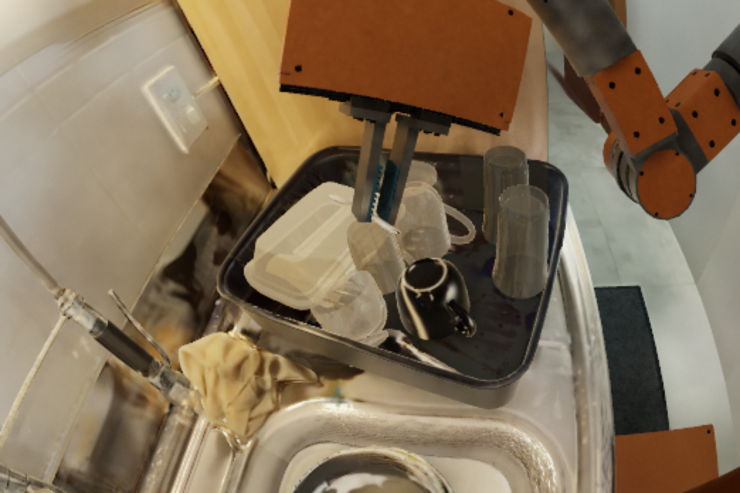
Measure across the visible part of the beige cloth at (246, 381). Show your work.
True size ≈ 13.6 cm
Opposite edges: (206, 335), (274, 412)
Apparent size = √((274 - 206)² + (412 - 335)²) = 103 px
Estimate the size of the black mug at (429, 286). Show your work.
True size ≈ 9.0 cm
Opposite edges: (422, 259), (442, 338)
Apparent size = √((442 - 422)² + (338 - 259)²) = 81 px
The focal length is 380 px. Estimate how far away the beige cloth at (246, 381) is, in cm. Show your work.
Depth = focal length · true size / apparent size = 380 · 13.6 / 103 = 50.2 cm
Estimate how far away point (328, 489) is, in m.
0.42
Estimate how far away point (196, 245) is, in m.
0.52
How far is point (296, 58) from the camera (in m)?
0.19
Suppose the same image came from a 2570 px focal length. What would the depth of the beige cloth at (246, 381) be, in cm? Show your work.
Depth = focal length · true size / apparent size = 2570 · 13.6 / 103 = 339.3 cm
